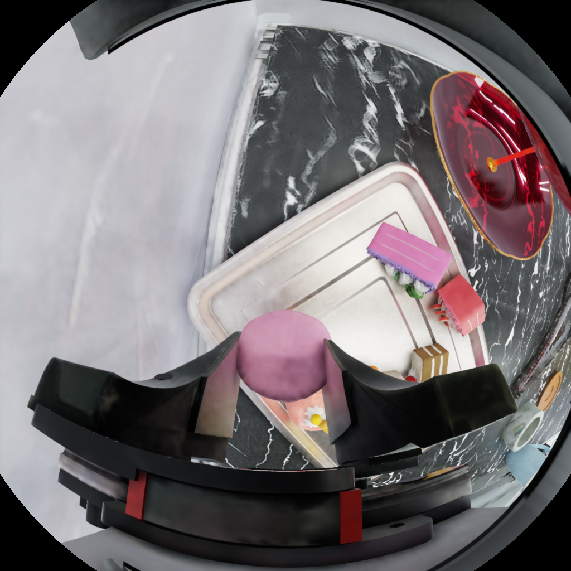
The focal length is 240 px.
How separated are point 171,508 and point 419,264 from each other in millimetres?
203

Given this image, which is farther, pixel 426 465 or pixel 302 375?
pixel 426 465

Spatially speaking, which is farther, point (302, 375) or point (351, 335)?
point (351, 335)

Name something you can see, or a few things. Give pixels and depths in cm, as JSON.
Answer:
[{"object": "pink round cake", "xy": [290, 360], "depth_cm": 12.4}, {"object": "red cake slice", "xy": [454, 309], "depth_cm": 17.8}, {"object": "pink purple cake slice", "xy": [419, 255], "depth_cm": 17.3}]

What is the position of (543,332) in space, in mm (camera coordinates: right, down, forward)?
(441, 81, 222)

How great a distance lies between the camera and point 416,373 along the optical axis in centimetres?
20.5

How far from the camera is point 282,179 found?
7.79 inches

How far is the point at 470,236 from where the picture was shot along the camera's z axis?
203mm

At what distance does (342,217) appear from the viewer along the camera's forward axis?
7.90 inches

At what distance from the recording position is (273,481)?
0.021 meters

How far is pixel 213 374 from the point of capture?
8.2 centimetres

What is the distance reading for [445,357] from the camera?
191 millimetres

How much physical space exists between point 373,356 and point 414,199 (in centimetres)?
16.1

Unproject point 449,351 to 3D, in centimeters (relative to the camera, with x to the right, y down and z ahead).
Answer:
(18.8, 7.5, 21.8)

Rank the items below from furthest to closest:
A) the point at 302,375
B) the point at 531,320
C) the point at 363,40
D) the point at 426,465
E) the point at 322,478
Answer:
the point at 426,465
the point at 531,320
the point at 363,40
the point at 302,375
the point at 322,478

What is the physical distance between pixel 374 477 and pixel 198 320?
313mm

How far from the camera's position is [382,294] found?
210 mm

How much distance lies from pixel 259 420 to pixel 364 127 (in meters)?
0.329
